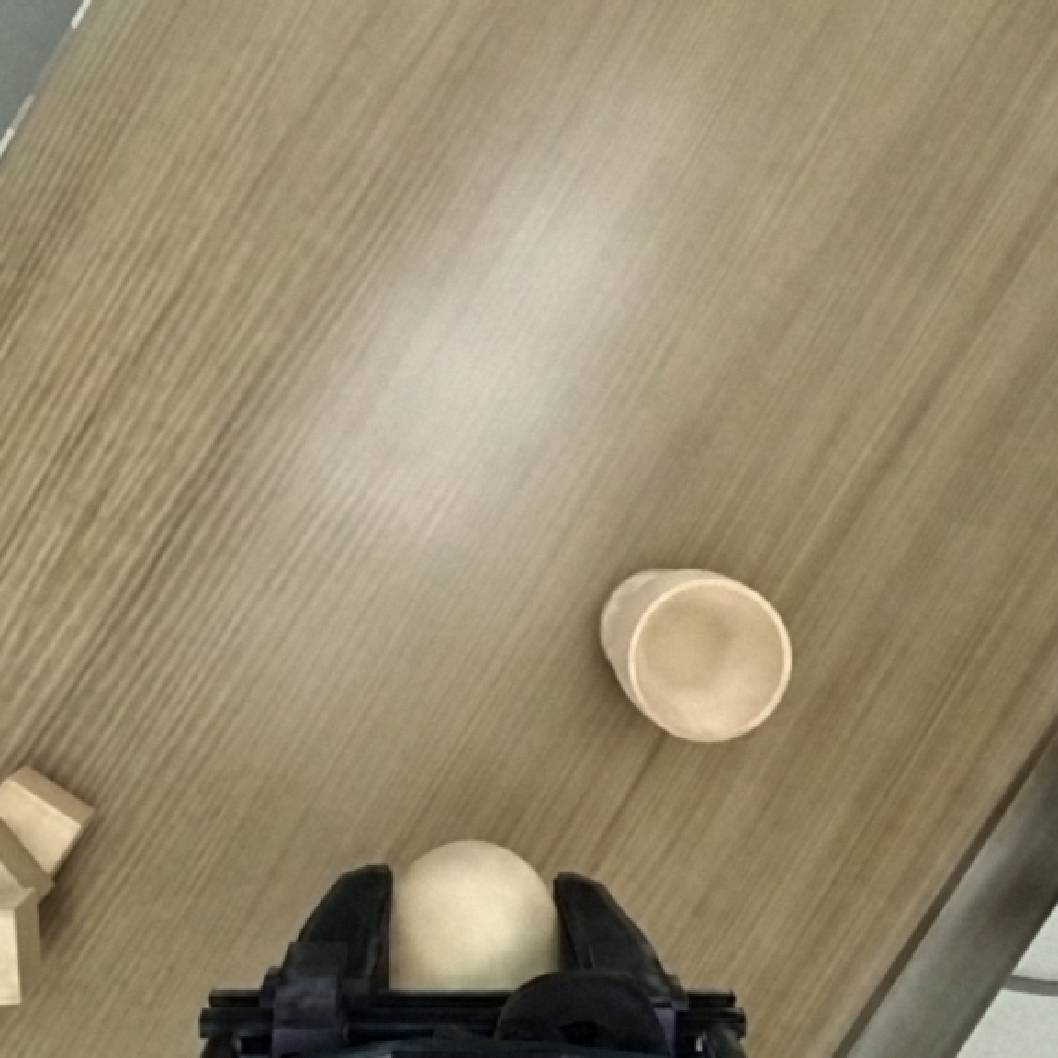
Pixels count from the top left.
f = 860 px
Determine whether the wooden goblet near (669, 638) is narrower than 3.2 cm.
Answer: no
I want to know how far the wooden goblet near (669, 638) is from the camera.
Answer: Somewhere near 27.0 cm.
